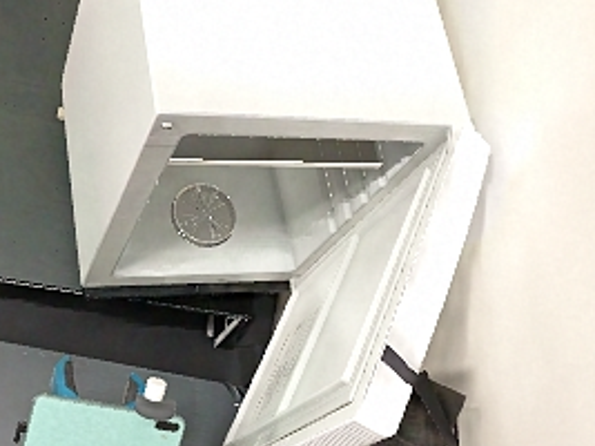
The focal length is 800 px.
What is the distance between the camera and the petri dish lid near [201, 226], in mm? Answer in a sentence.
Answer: In this image, the depth of the petri dish lid near [201, 226] is roughly 1112 millimeters.
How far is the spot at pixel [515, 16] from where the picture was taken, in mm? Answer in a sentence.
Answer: The estimated depth of the spot at pixel [515, 16] from the camera is 877 millimeters.
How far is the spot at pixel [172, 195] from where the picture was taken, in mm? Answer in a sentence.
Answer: From the viewpoint of this photo, the spot at pixel [172, 195] is 1138 millimeters away.
